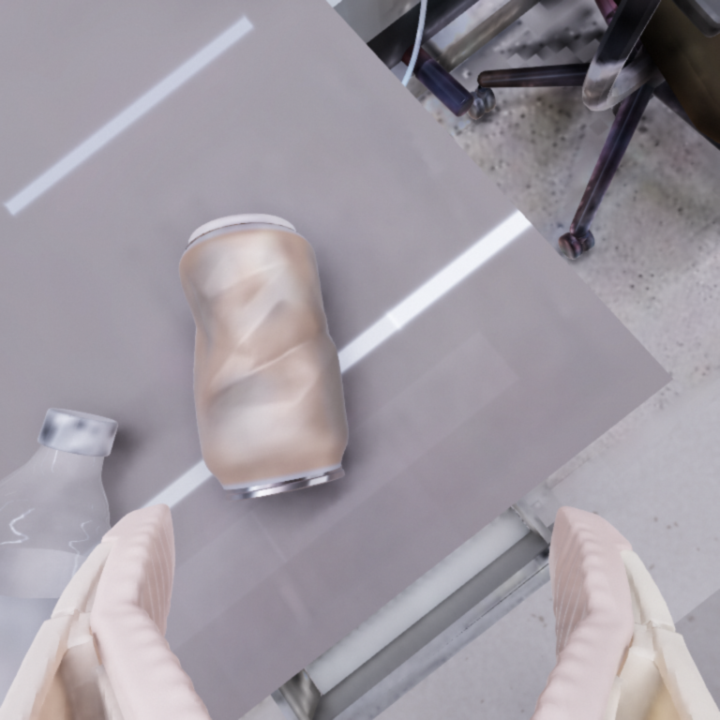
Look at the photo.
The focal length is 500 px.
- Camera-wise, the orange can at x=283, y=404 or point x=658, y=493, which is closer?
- the orange can at x=283, y=404
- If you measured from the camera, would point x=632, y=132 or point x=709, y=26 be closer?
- point x=709, y=26
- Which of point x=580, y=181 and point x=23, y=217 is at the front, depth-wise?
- point x=23, y=217
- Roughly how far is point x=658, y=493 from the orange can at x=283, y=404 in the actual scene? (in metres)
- roughly 1.101 m
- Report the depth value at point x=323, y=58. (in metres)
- roughly 0.291 m
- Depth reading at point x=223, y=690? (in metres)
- roughly 0.249 m
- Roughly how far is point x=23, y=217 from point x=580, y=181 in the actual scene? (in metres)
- roughly 1.157 m
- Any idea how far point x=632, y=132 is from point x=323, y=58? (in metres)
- roughly 0.965 m
